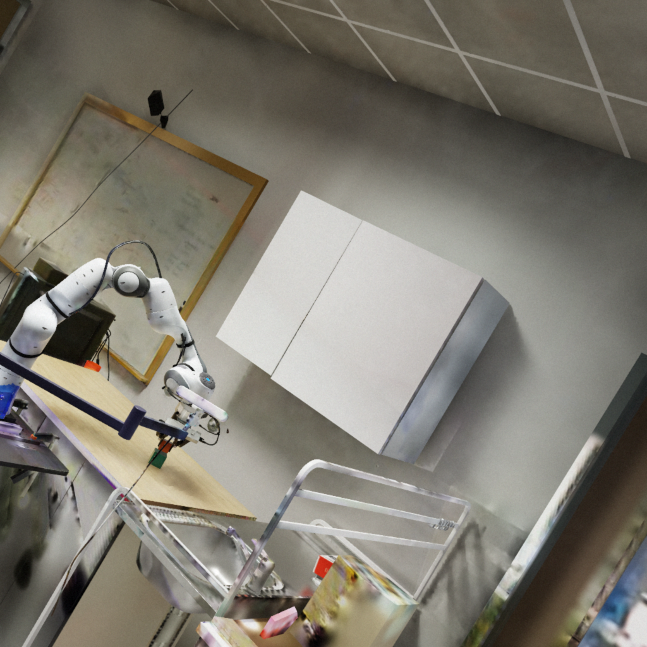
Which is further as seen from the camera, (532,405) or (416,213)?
(416,213)

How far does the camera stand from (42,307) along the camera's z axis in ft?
8.219

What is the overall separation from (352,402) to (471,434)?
0.487 metres

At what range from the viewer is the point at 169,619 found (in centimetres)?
231.3

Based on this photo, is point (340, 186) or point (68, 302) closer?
point (68, 302)

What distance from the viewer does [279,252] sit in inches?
129.52

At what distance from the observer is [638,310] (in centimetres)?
274.1

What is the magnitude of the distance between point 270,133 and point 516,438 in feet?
6.854

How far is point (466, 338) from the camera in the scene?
286.4 centimetres

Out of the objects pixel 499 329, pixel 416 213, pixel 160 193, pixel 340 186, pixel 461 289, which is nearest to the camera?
pixel 461 289

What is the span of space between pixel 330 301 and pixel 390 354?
14.78 inches

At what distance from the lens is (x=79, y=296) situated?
8.256 feet

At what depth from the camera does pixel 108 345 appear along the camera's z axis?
156.57 inches

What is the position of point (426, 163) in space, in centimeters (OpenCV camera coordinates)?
(46.6, -72.3, 340.6)

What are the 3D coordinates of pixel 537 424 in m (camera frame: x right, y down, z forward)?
(0.800, 0.379, 2.811)

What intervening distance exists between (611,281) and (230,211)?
77.74 inches

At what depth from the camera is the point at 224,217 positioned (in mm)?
3955
